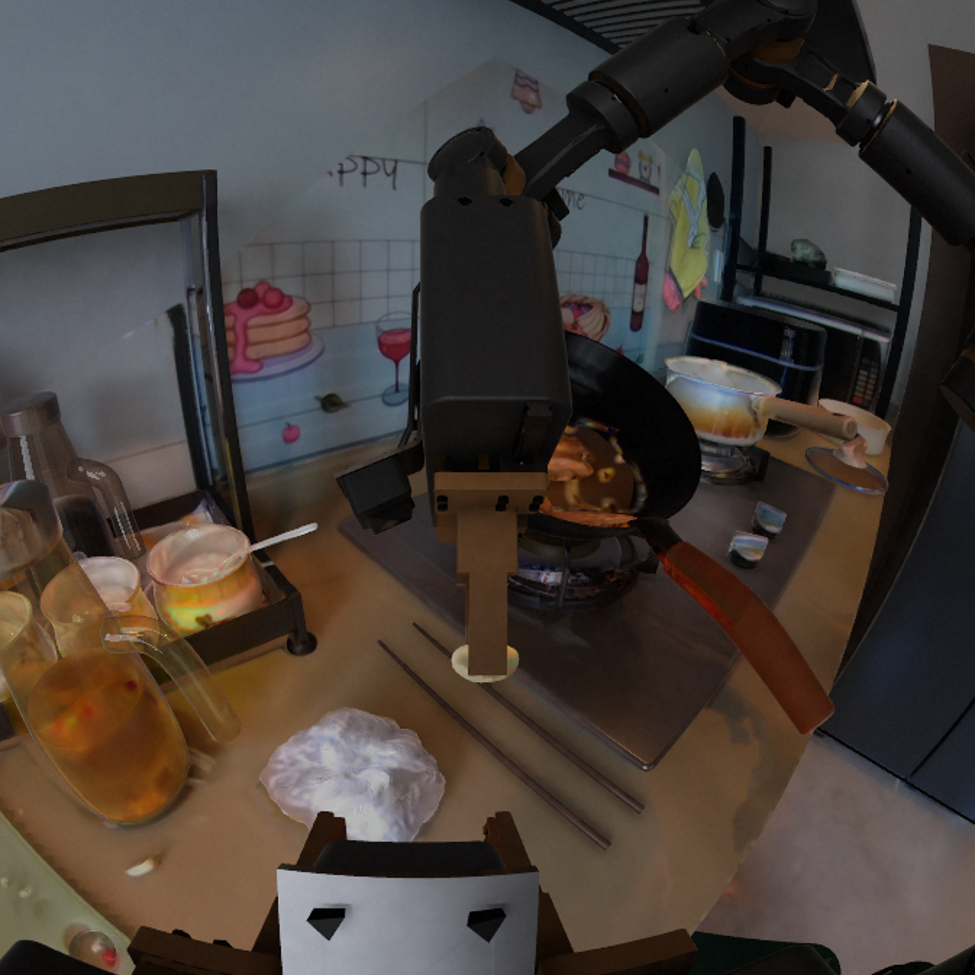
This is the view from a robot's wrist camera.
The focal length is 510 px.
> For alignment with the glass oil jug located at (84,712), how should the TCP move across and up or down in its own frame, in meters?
The alignment correction needed for the glass oil jug located at (84,712) in gripper coordinates is 0.16 meters left and 0.02 meters down.
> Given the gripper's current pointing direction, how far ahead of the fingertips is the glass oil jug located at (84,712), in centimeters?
It's 8 centimeters.
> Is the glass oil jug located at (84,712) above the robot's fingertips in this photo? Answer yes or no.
Yes.
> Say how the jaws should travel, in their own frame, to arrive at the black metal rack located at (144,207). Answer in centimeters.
Move the gripper 19 centimeters left, 28 centimeters up and 18 centimeters forward.
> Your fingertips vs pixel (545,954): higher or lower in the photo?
In the photo, the fingertips appear higher than pixel (545,954).
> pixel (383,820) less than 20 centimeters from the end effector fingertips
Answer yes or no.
yes
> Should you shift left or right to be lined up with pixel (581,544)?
Looks like right.
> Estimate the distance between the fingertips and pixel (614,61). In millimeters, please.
Looks like 410 millimeters.
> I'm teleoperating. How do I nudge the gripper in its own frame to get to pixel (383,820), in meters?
Using the gripper's own axes, the move from the fingertips to pixel (383,820) is 0.02 meters left, 0.09 meters down and 0.11 meters forward.
